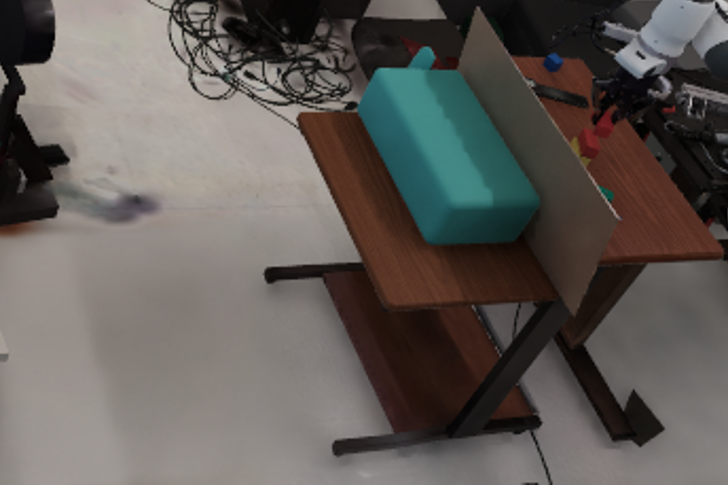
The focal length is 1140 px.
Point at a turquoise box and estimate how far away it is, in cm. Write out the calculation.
Position in the image: (434, 151)
Edge pixels: (399, 68), (495, 243)
Size in the image = √((495 - 399)² + (243 - 68)²) = 200 px
Physical size ≈ 42.5 cm
Depth = focal length × physical size / size in the image = 1140 × 42.5 / 200 = 242.2 cm
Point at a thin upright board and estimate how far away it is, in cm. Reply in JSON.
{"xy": [561, 244], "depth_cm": 224.1}
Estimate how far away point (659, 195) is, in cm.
239.4
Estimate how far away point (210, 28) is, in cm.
366.5
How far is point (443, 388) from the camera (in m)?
2.748
